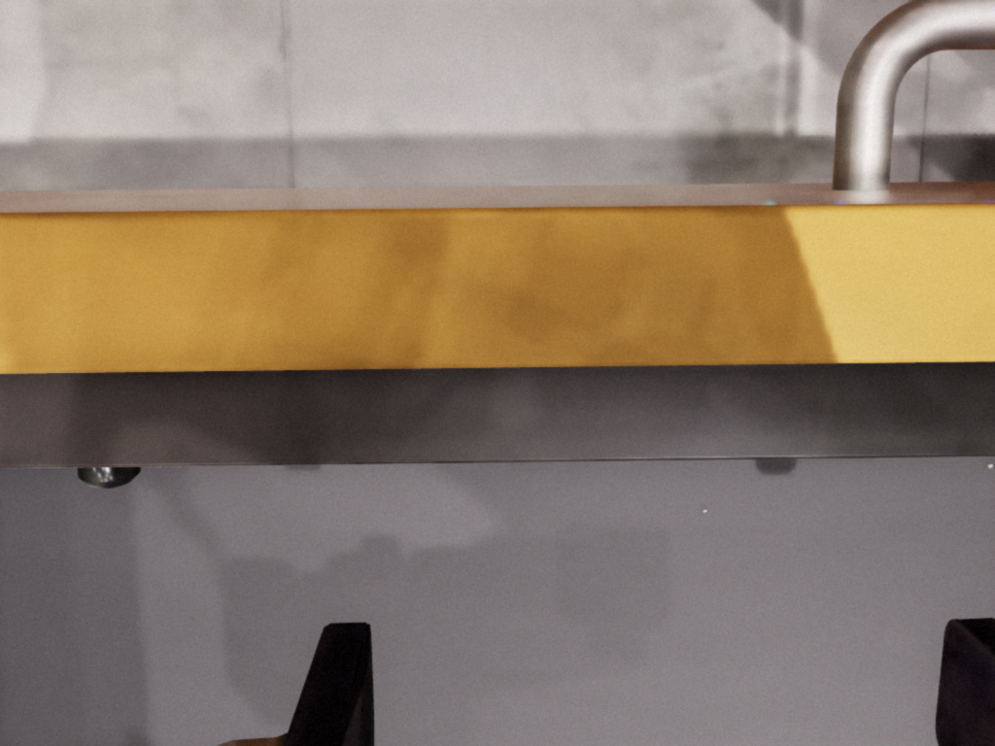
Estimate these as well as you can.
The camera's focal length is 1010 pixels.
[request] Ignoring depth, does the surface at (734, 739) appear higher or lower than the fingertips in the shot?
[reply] lower
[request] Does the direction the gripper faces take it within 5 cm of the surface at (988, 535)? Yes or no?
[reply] no
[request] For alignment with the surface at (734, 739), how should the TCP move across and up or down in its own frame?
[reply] 2.7 cm right, 4.3 cm down
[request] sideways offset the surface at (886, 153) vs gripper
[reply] 4.2 cm right
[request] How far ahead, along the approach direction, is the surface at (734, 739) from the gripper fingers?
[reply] 4.1 cm
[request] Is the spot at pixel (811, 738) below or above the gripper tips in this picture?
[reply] below
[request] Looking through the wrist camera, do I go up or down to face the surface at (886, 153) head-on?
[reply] up
